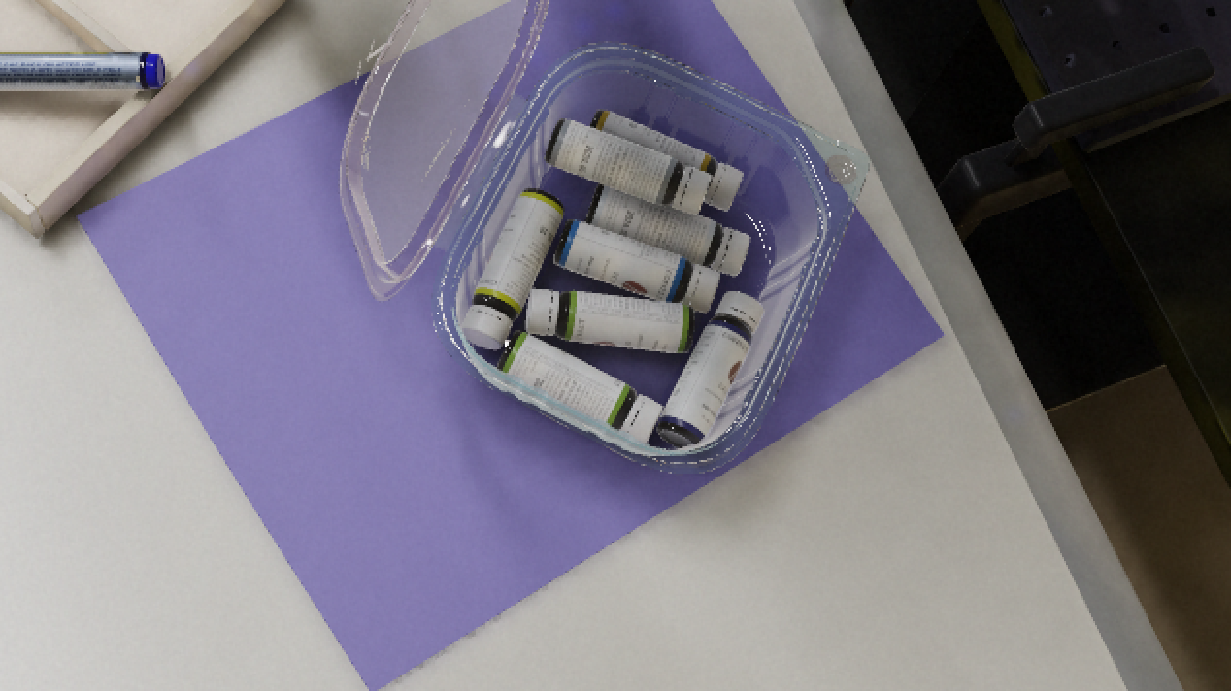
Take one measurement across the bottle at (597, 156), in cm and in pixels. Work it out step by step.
Real size ≈ 6.4 cm
Endpoints: (551, 139), (679, 186)
Size in the image = √((679 − 551)² + (186 − 139)²) = 136 px
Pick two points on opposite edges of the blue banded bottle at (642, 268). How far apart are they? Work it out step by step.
Real size ≈ 6.5 cm
Endpoints: (559, 240), (689, 284)
Size in the image = √((689 − 559)² + (284 − 240)²) = 137 px
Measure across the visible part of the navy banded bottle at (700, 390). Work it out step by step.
Real size ≈ 6.7 cm
Endpoints: (673, 446), (737, 318)
Size in the image = √((737 − 673)² + (446 − 318)²) = 143 px
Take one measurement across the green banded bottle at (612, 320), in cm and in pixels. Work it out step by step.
Real size ≈ 6.4 cm
Endpoints: (557, 314), (692, 330)
Size in the image = √((692 − 557)² + (330 − 314)²) = 136 px
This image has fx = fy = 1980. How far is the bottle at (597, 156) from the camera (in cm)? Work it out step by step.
Distance = focal length × real size / size in the image = 1980 × 6.4 / 136 = 93.2 cm
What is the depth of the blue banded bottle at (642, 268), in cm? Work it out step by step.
Distance = focal length × real size / size in the image = 1980 × 6.5 / 137 = 93.9 cm
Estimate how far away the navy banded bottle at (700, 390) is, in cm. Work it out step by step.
Distance = focal length × real size / size in the image = 1980 × 6.7 / 143 = 92.8 cm
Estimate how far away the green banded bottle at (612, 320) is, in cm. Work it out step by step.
Distance = focal length × real size / size in the image = 1980 × 6.4 / 136 = 93.2 cm
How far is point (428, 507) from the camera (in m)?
0.904
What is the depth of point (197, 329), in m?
0.915
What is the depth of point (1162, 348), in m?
0.997
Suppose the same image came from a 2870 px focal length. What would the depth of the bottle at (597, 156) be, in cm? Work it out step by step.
Distance = focal length × real size / size in the image = 2870 × 6.4 / 136 = 135.1 cm
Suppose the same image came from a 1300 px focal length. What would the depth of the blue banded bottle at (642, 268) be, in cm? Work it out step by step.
Distance = focal length × real size / size in the image = 1300 × 6.5 / 137 = 61.7 cm
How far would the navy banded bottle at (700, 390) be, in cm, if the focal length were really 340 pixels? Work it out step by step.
Distance = focal length × real size / size in the image = 340 × 6.7 / 143 = 15.9 cm
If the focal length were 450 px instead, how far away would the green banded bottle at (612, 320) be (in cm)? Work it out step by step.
Distance = focal length × real size / size in the image = 450 × 6.4 / 136 = 21.2 cm
